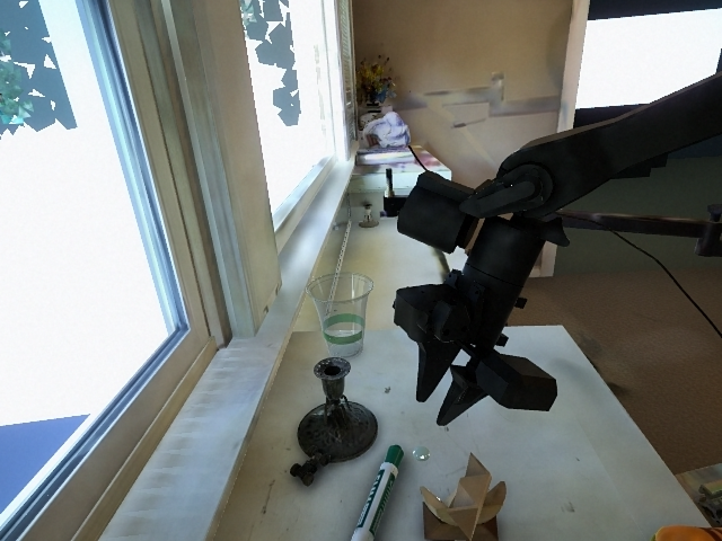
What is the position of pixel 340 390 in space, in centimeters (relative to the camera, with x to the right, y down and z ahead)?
(-2.3, 13.1, 45.8)

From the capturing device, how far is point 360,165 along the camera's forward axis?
207.4 cm

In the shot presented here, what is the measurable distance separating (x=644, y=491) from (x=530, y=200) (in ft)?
1.003

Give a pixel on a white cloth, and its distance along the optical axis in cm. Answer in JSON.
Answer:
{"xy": [395, 135], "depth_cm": 206.1}

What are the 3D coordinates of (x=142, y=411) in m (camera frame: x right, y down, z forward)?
(-0.197, 0.128, 0.380)

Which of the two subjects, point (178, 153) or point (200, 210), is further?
point (200, 210)

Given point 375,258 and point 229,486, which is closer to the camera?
point 229,486

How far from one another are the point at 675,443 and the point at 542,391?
1.907m

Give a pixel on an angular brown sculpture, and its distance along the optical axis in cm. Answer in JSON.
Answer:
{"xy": [466, 508], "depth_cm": 32.3}

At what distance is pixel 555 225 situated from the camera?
14.22 inches

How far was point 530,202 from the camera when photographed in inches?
12.97

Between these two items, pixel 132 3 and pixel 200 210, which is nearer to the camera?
pixel 132 3

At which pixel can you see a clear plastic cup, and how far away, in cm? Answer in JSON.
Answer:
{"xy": [349, 329], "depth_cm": 58.9}

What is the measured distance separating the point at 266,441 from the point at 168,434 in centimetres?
11.7

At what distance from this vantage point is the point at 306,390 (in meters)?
0.562

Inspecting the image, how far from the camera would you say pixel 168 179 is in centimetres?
43.7

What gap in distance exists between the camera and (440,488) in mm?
415

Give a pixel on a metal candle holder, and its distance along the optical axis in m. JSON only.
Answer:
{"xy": [358, 424], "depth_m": 0.481}

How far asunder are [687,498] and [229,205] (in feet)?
1.787

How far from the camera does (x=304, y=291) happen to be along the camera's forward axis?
67.6 cm

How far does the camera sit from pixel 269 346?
0.534 metres
